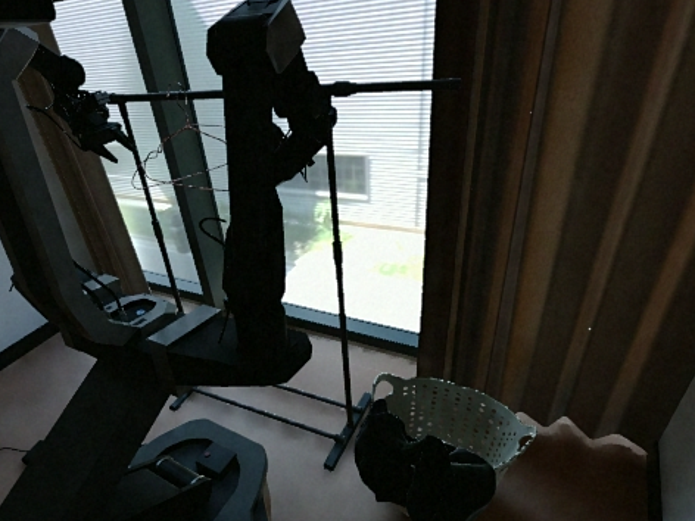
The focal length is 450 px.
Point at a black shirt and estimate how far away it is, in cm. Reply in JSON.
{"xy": [373, 471], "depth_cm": 118.2}
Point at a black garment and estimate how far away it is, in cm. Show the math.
Position in the image: (441, 496)
Endpoints: (409, 488), (496, 476)
Size in pixels = √((496 − 409)² + (488 − 476)²) = 88 px
Real size ≈ 20.3 cm
Depth = focal length × real size ÷ size in pixels = 450 × 20.3 ÷ 88 = 103.8 cm
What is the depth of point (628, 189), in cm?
108.1
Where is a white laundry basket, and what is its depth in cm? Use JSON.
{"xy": [396, 402], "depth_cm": 138.9}
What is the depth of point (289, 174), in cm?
83.3
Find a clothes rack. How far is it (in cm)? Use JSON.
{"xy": [337, 255], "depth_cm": 119.9}
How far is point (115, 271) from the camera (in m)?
2.321
